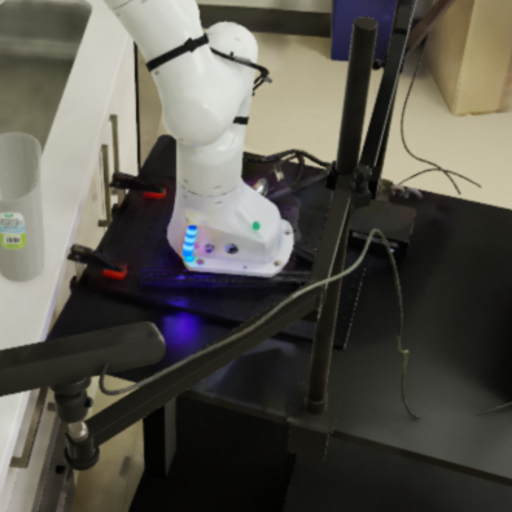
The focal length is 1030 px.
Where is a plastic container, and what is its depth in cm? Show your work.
Position in the image: (11, 196)
Edges: (8, 132), (13, 281)
Apparent span = √((13 - 8)² + (281 - 132)²) = 149 px
Physical span ≈ 25.1 cm
Distance from the camera = focal length × physical span / apparent span = 1030 × 25.1 / 149 = 173.5 cm
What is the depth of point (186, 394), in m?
1.651
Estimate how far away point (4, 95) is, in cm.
238.4
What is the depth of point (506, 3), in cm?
318.8
